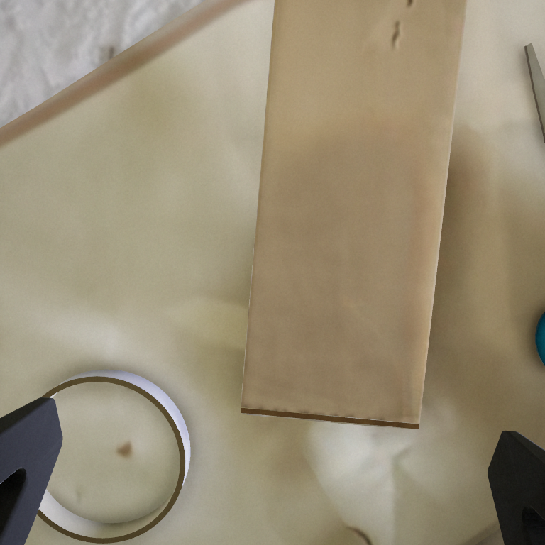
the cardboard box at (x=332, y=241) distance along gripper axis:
67 millimeters
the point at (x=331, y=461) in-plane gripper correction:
right 25 millimeters, then down 104 millimeters
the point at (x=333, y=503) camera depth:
227 millimeters
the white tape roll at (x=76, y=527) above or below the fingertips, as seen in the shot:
below
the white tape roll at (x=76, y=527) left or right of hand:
left
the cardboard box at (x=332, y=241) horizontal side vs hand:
right
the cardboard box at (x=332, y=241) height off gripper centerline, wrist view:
up 20 millimeters
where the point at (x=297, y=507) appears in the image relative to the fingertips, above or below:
below
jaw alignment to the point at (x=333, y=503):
right 26 millimeters, then down 123 millimeters
